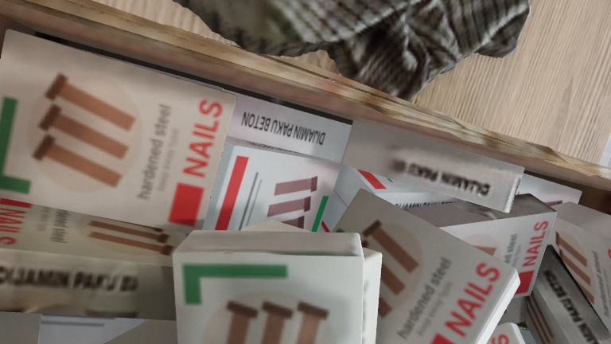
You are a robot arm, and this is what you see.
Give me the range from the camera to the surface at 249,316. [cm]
It's about 16.0 centimetres away.
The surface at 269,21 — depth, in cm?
The camera is 30.4 centimetres from the surface at 269,21.
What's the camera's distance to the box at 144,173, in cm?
Somewhere near 19.4 centimetres.
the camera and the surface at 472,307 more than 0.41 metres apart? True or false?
False.
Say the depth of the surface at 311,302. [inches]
It's roughly 6.2 inches from the lens.
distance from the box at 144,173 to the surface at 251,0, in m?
Approximately 0.158 metres.
